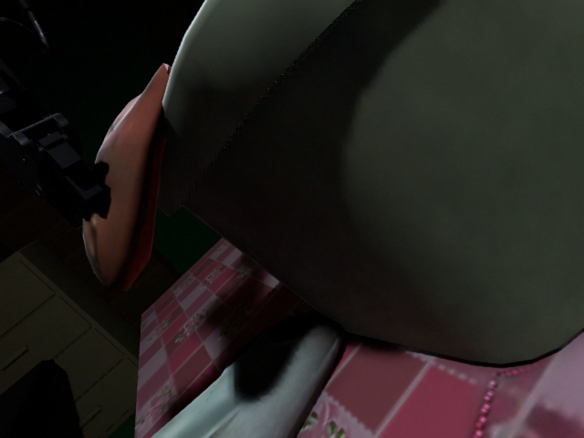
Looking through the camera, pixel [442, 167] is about 18.5 centimetres away.
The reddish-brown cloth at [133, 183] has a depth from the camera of 19.8 centimetres.
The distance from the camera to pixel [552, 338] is 23.4 centimetres.
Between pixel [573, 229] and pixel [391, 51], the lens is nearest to pixel [391, 51].
